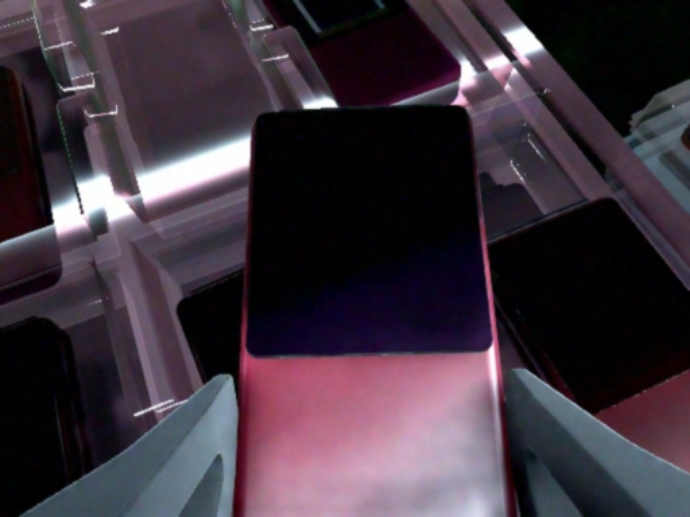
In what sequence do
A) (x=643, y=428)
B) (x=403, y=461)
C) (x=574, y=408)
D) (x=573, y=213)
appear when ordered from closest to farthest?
(x=574, y=408), (x=403, y=461), (x=643, y=428), (x=573, y=213)

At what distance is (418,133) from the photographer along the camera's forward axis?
0.137 meters

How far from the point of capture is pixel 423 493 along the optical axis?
0.110 meters

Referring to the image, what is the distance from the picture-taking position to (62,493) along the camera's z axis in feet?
0.230

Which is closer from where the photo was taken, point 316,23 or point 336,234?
point 336,234

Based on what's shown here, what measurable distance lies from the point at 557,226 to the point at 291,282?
105 mm

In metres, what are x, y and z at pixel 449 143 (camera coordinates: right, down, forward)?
(0.024, -0.026, 0.135)

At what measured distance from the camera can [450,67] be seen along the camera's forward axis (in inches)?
9.06

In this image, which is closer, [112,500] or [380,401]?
[112,500]

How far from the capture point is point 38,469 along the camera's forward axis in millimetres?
162

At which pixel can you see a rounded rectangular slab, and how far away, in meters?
[386, 453], 0.113 meters

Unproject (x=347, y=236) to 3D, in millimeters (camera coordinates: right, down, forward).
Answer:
(0, -5, 128)

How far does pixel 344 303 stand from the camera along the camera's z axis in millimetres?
122

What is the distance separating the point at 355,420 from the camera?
115 millimetres

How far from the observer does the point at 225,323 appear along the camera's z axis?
0.181 m

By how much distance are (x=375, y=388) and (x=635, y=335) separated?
0.096 metres

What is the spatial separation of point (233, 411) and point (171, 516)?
0.035 m
